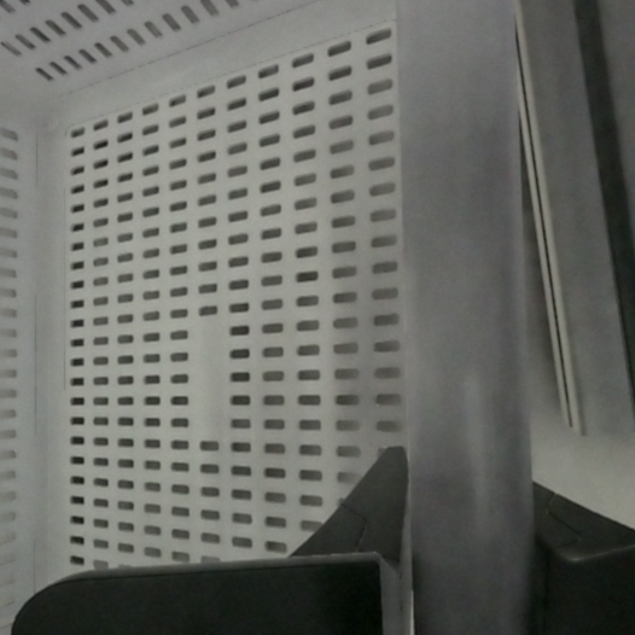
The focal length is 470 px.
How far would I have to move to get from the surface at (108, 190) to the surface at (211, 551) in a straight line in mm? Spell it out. One hundred seventy-two millimetres.
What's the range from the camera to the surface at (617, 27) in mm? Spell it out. One hundred forty-six millimetres.
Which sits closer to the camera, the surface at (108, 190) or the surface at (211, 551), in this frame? The surface at (211, 551).
